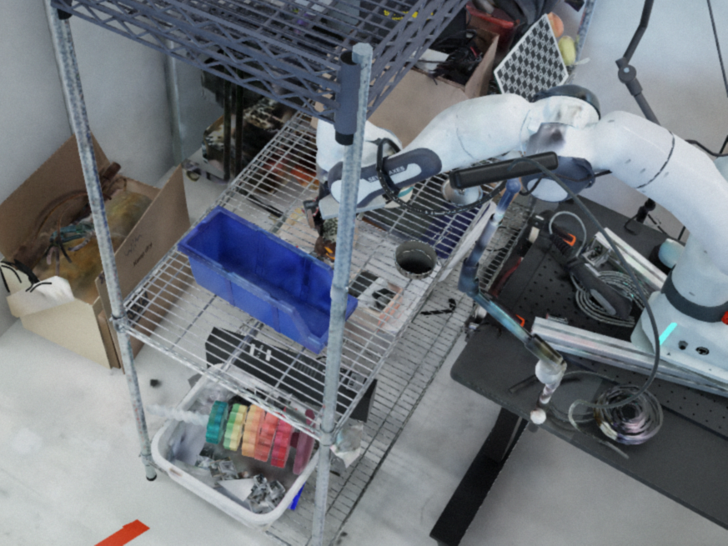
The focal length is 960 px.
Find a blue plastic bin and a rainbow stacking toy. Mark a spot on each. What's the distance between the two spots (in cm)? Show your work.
Blue plastic bin: at (283, 291), depth ≈ 206.2 cm
Rainbow stacking toy: at (298, 439), depth ≈ 223.1 cm
Gap across the image ≈ 35.7 cm
Depth gap = 223.1 - 206.2 = 16.9 cm
Total distance = √(gap across the image² + depth gap²) = √(35.7² + 16.9²) = 39.5 cm
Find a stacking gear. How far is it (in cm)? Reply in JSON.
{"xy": [268, 438], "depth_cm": 223.4}
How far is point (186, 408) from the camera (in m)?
2.389
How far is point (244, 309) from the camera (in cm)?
201.5
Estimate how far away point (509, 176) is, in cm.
146.0
